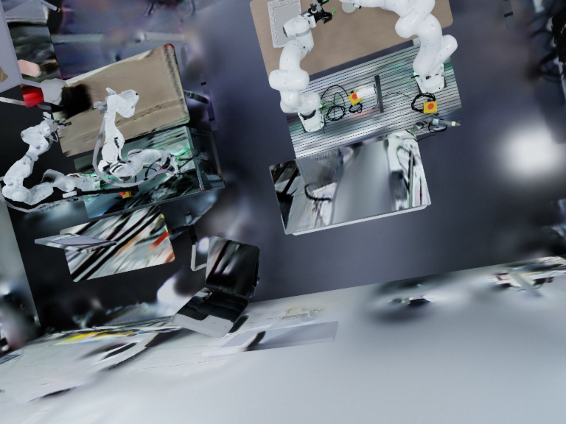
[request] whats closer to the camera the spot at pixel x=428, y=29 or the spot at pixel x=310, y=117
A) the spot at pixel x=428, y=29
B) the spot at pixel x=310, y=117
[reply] A
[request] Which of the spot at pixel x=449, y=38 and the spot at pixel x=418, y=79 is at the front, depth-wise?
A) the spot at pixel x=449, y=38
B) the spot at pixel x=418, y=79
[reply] A
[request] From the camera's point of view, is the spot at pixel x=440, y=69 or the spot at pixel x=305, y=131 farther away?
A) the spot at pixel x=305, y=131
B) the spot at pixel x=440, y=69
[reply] A
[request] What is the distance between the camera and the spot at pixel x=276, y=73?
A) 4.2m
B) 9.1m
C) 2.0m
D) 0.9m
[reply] C
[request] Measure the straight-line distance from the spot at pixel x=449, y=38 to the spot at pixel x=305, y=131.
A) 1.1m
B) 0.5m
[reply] A
